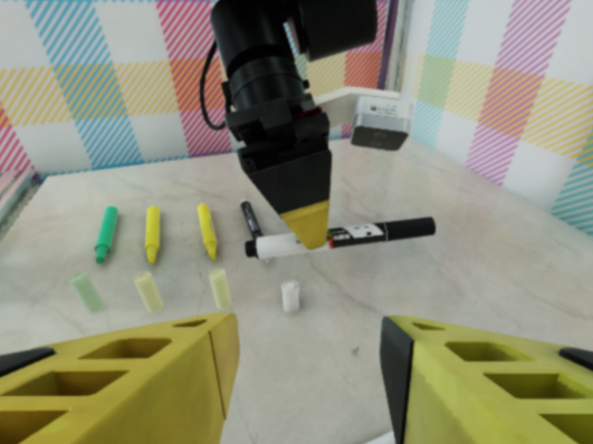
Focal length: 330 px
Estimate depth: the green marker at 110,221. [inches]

17.2 inches.

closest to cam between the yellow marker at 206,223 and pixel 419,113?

The yellow marker at 206,223.

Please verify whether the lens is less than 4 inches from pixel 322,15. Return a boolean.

False

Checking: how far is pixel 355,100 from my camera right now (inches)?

9.5 inches.

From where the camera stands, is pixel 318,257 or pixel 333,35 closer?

Pixel 333,35.

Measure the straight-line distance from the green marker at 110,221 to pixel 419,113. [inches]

23.9 inches.

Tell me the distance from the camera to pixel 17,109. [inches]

22.6 inches.

